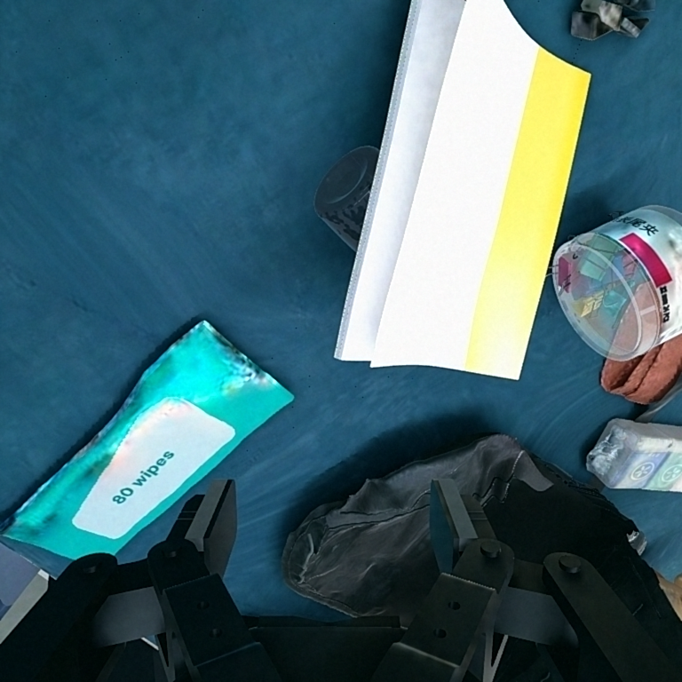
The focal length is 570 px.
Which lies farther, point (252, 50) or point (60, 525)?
point (60, 525)

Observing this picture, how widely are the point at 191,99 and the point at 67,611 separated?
0.271 m

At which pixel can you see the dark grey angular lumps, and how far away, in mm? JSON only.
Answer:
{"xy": [597, 26], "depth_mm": 347}

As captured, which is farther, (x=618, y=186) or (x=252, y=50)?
(x=618, y=186)

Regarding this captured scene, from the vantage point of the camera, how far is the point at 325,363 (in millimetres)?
447

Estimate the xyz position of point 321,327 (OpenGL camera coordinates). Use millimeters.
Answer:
(-14, 10, -427)

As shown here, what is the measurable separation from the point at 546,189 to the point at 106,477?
36.8 centimetres

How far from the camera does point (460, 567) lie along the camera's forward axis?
0.459 ft

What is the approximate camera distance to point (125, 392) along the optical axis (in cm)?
40.0

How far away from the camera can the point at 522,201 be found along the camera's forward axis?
37.7 cm

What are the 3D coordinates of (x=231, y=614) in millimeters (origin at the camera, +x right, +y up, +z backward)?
(-22, -56, -117)

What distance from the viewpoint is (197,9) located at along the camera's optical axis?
0.292 metres

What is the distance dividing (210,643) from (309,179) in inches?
11.78

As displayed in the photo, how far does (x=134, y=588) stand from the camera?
140mm

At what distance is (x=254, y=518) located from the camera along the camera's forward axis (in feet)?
1.694

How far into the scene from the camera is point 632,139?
43.0 centimetres

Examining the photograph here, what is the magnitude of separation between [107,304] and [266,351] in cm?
11.5

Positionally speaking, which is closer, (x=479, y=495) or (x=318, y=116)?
(x=318, y=116)
